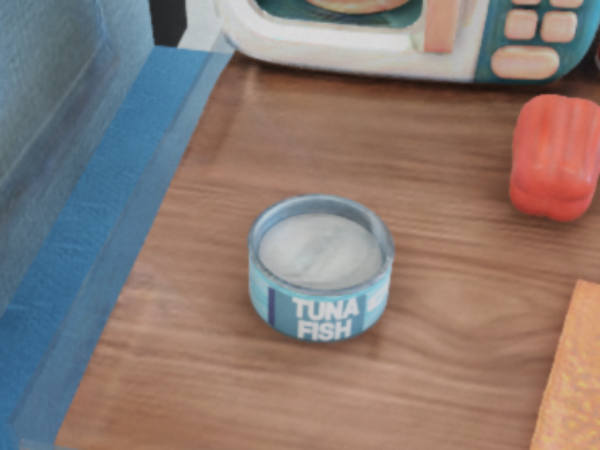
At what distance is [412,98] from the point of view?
1.724 feet

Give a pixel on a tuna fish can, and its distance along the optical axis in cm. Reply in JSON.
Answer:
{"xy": [313, 289], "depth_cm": 36.5}

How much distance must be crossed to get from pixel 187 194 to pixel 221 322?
90 mm

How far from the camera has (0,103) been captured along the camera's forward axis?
0.61 m

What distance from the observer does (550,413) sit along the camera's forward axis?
1.185 ft

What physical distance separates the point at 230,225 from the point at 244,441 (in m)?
0.13

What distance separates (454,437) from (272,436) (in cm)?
7.3

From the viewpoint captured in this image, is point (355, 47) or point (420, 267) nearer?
point (420, 267)

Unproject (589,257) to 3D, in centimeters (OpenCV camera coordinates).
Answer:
(14.1, 1.6, 43.1)

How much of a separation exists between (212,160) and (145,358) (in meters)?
0.14

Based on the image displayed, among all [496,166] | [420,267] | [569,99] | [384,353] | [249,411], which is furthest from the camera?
[496,166]

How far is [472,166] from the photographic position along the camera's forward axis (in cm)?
48.0

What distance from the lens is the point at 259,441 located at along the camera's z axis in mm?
350

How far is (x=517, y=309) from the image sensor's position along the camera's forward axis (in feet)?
1.33

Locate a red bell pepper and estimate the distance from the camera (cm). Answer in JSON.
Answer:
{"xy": [561, 164], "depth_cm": 42.5}

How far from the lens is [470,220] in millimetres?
448

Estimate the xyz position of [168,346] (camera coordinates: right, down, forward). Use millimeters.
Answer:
(-58, 54, 383)

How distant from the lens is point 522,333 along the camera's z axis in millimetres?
395

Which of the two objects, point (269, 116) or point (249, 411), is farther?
point (269, 116)
